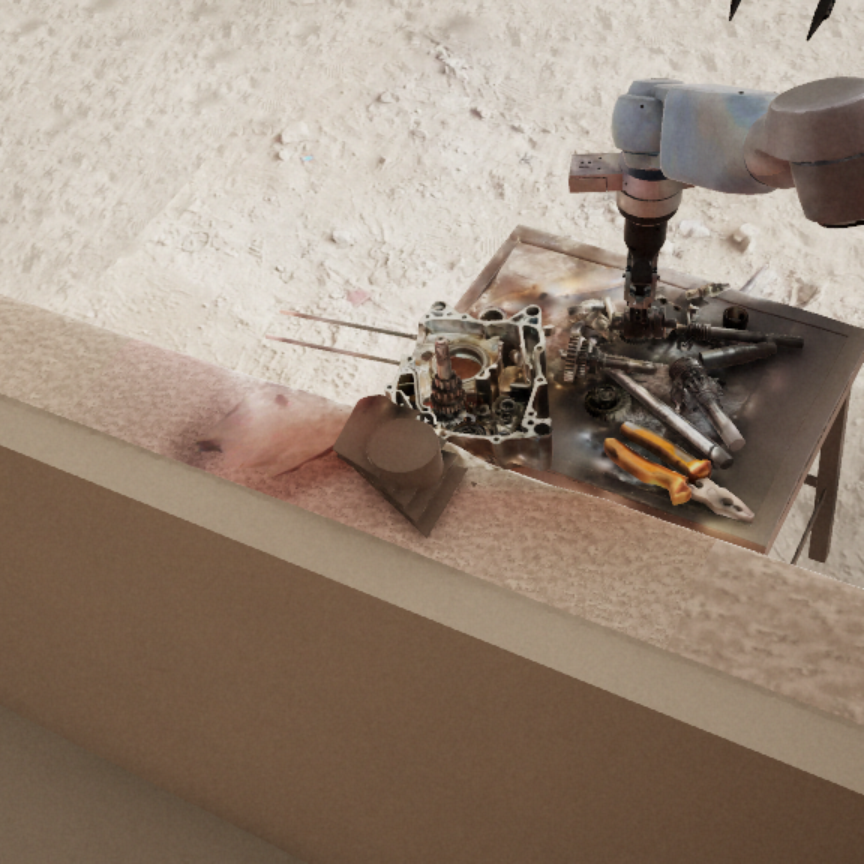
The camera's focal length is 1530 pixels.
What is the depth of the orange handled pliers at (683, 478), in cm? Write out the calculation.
True size ≈ 19.7 cm
Edge pixels: (607, 438), (754, 516)
Size in pixels = √((754 − 607)² + (516 − 438)²) = 166 px
Depth = focal length × true size / size in pixels = 1530 × 19.7 / 166 = 181.6 cm
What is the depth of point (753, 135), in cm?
141.5
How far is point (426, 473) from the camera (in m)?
1.49
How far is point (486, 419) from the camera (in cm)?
190.0
